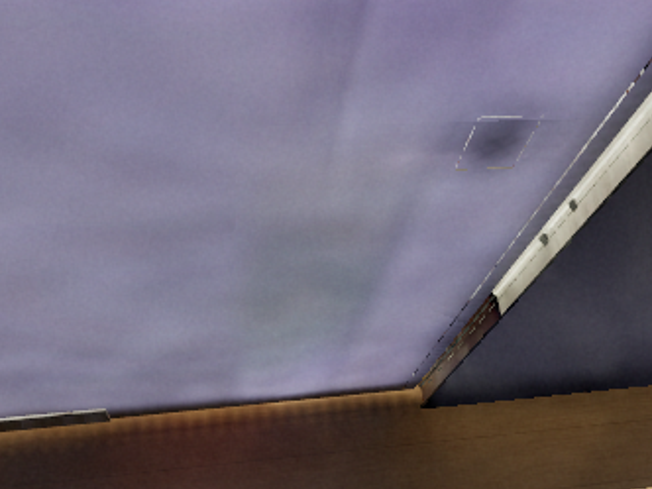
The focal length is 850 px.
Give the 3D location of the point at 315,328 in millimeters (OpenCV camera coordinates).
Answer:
(-18, 152, 1546)

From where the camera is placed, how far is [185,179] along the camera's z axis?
979 millimetres

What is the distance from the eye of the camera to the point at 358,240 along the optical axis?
119.5 centimetres

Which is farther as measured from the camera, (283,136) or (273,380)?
(273,380)

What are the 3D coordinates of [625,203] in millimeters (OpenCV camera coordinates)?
(378, -52, 1049)

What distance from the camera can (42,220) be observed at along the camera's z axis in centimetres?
103.7

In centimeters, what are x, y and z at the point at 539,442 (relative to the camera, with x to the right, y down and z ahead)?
(52.0, 48.4, 206.2)

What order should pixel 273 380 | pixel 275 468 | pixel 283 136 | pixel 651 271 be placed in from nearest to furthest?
pixel 283 136 → pixel 651 271 → pixel 273 380 → pixel 275 468

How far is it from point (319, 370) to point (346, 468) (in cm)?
31.6

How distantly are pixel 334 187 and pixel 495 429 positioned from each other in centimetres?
122.0

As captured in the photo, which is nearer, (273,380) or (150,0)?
(150,0)

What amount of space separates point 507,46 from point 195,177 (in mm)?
384

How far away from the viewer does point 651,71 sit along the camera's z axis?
2.836ft

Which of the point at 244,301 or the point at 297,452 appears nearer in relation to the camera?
the point at 244,301

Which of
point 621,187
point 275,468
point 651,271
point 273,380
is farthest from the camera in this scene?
point 275,468

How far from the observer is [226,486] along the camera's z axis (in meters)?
1.95

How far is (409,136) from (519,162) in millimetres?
168

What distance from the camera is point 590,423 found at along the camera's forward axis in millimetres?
2095

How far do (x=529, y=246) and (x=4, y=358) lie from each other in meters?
0.90

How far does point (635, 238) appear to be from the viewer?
45.94 inches

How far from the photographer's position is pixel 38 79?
2.558ft

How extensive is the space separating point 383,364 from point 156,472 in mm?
569

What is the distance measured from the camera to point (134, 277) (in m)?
1.23
